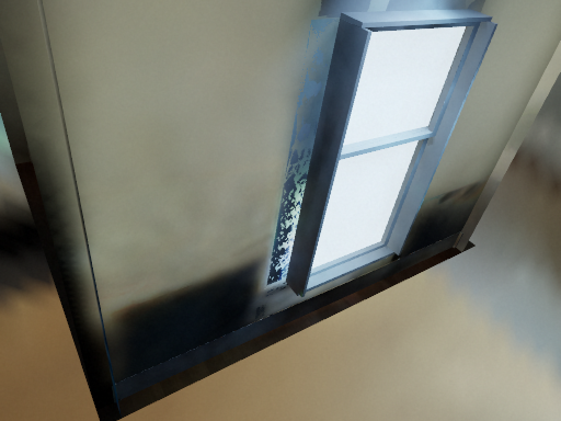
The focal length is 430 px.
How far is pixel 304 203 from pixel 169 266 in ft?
2.46

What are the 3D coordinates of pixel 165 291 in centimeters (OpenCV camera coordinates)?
(-55.6, 39.1, 209.1)

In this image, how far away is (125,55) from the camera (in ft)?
4.39

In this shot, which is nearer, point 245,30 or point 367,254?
point 245,30

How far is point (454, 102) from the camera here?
2291mm

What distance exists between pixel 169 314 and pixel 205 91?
1.19 meters

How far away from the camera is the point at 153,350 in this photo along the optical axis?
2318 mm

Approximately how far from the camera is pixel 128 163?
5.148ft

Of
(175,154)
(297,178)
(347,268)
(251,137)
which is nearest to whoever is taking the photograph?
(175,154)

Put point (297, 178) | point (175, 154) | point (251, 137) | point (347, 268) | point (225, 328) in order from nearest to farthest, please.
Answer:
point (175, 154)
point (251, 137)
point (297, 178)
point (225, 328)
point (347, 268)

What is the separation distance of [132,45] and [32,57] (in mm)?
280

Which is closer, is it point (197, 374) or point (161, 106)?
point (161, 106)

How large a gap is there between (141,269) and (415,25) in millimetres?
1588

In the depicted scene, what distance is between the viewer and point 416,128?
2414 mm

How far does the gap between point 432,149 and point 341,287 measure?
118.7 cm

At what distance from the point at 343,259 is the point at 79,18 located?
2042 millimetres

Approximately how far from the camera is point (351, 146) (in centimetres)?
214.8

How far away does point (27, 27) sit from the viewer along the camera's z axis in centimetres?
115.8

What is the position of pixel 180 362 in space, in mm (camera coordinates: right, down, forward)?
(-588, 889, 2526)

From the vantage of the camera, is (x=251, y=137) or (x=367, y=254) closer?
(x=251, y=137)

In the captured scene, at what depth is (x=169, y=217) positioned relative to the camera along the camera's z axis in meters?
1.83

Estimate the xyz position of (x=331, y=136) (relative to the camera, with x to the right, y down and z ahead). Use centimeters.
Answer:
(22.9, -33.2, 193.4)

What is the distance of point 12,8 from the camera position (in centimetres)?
111.5
